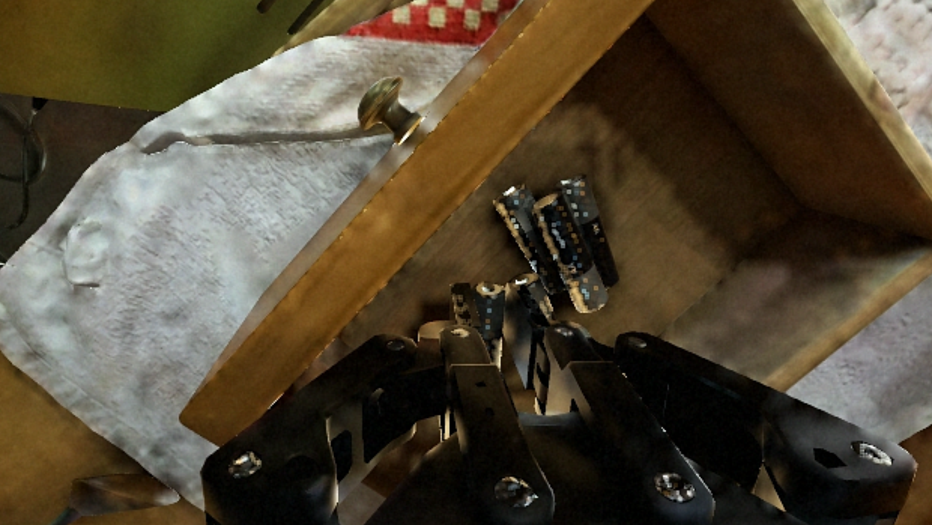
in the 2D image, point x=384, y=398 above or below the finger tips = below
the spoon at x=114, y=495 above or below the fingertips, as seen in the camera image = below
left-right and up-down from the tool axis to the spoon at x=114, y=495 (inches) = 7.3 to the left, 4.8 down
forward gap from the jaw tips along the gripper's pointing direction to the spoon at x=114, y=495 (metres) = 0.038
